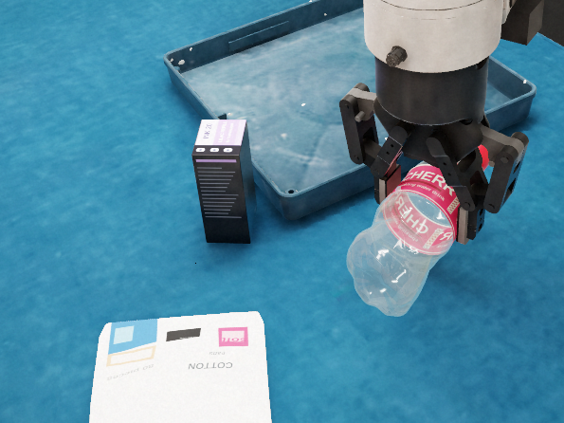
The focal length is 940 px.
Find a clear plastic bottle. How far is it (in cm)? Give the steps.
Pixel: (373, 261)
Edge pixels: (374, 217), (438, 259)
Size in pixels = sqrt((438 - 374)^2 + (259 - 217)^2) = 77 px
Real size ≈ 5.6 cm
Depth = focal length * real size / size in pixels = 940 * 5.6 / 77 = 68.4 cm
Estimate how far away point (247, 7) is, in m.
1.13
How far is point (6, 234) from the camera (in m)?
0.85
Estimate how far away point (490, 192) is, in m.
0.66
